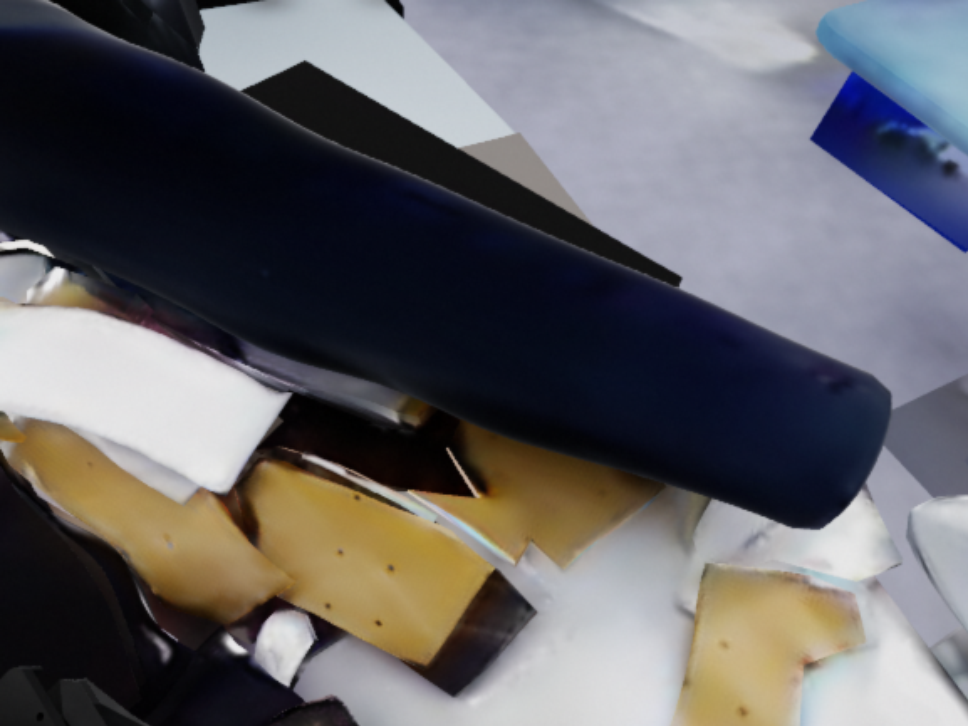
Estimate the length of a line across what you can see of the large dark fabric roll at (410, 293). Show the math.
Real span ≈ 15.2 cm
Edges: (370, 382), (456, 193)
Span in the image = √((456 − 370)² + (382 − 193)²) = 208 px
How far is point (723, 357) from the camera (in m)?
0.499
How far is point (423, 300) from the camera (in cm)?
49.8
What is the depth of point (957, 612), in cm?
63.0
